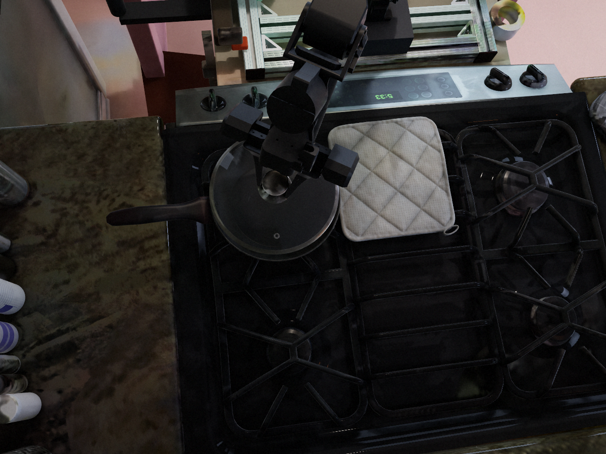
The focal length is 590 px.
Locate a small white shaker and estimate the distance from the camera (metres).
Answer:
(33, 407), 0.873 metres

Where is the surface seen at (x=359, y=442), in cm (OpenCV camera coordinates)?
(8.8, 33.8, 91.9)

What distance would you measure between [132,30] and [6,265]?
0.898m

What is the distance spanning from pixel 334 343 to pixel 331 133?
34.8cm

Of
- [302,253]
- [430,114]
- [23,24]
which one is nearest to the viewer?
[302,253]

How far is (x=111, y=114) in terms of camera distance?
1995mm

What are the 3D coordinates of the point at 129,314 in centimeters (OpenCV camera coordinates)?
(-28.0, 14.2, 94.7)

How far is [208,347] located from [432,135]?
1.667 feet

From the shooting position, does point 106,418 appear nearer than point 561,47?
Yes

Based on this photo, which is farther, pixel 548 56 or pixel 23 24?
pixel 548 56

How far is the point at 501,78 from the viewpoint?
3.604 feet

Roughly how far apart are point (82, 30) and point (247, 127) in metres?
1.570

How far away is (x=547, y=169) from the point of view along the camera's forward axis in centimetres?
107.5

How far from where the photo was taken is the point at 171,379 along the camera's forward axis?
3.045 feet

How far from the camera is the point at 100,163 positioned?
1.005 m

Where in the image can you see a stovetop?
[485,128]

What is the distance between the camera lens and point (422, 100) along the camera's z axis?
1.080 meters

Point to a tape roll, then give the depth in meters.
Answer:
[500, 30], 1.205 meters

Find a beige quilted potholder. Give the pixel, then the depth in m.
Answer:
(390, 199), 0.954 m

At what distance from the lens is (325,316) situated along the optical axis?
978 mm

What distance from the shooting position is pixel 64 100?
154.5 centimetres
